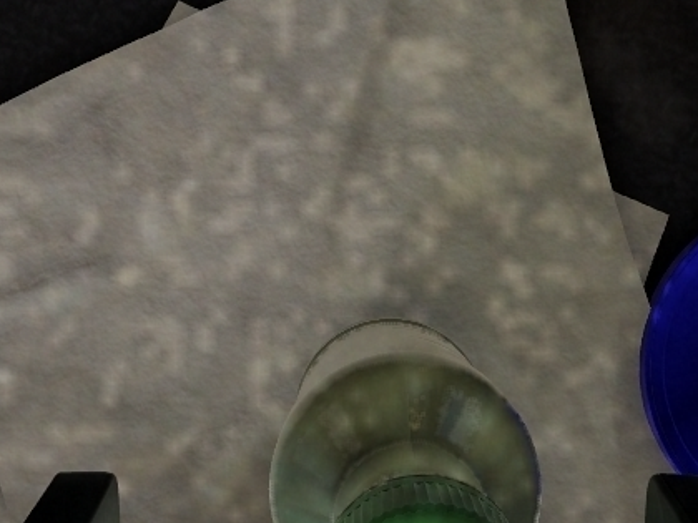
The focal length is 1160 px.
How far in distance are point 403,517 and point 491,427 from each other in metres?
0.059

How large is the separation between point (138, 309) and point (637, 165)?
0.133 m

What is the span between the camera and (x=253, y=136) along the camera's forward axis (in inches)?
11.55

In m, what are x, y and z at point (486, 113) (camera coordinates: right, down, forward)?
(0.035, -0.037, 0.292)

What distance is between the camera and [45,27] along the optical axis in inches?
11.85

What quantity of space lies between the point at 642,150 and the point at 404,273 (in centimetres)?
7.0

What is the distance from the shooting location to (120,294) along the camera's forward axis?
11.55 inches

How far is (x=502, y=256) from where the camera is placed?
0.293 m

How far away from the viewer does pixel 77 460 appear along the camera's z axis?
291 mm

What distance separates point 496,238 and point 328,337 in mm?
49

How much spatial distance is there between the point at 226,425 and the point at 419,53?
106 millimetres

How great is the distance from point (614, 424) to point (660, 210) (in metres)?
0.057

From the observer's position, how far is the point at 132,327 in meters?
0.293

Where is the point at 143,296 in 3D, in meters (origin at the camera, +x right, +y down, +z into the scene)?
(-0.052, 0.009, 0.294)

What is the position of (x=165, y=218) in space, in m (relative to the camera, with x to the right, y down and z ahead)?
(-0.046, -0.011, 0.292)

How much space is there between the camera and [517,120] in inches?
11.50

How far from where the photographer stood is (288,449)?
7.63 inches

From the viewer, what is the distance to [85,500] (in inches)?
4.96
